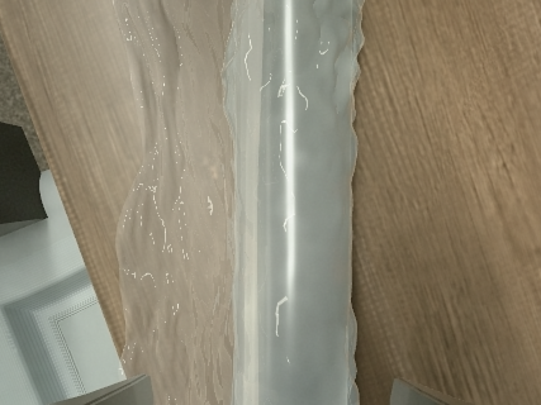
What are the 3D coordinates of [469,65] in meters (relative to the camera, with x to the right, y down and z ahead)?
(0.084, -0.058, 0.212)

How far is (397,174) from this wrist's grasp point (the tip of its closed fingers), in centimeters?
10.4

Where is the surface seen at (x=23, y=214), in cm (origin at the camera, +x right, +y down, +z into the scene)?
(-31.3, 1.5, 65.6)

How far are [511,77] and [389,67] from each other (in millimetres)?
51

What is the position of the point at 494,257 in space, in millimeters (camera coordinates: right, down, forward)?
(95, 23, 214)

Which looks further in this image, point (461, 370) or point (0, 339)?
point (0, 339)

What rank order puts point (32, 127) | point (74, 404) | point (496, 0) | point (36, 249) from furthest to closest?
1. point (32, 127)
2. point (36, 249)
3. point (496, 0)
4. point (74, 404)

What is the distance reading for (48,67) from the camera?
216 mm

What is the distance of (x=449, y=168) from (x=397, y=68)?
0.047 meters

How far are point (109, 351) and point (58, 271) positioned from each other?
0.454 feet

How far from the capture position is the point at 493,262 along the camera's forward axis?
21.4cm

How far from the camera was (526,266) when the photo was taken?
0.703 feet

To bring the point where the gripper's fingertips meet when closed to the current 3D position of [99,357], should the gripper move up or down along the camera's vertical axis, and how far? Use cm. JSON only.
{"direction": "down", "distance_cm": 16.9}

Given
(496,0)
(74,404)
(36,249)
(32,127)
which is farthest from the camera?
(32,127)

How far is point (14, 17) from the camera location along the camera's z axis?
0.216 m

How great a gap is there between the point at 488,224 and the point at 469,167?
0.084 feet

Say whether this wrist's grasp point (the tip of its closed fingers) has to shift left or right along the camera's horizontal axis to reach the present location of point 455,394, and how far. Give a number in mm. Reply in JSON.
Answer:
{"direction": "right", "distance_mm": 79}

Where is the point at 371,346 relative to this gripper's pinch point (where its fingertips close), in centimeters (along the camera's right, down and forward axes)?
(4.3, 0.5, 6.0)

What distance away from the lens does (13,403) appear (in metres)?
0.727

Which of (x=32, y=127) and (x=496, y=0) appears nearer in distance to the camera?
(x=496, y=0)

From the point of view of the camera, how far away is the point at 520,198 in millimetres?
213

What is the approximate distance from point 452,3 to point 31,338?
28.76 inches

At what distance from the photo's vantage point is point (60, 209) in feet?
2.352

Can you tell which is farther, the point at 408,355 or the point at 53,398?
the point at 53,398

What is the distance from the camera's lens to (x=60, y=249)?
2.358 feet

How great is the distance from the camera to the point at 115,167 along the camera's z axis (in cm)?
21.7

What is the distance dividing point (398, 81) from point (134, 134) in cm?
11.3
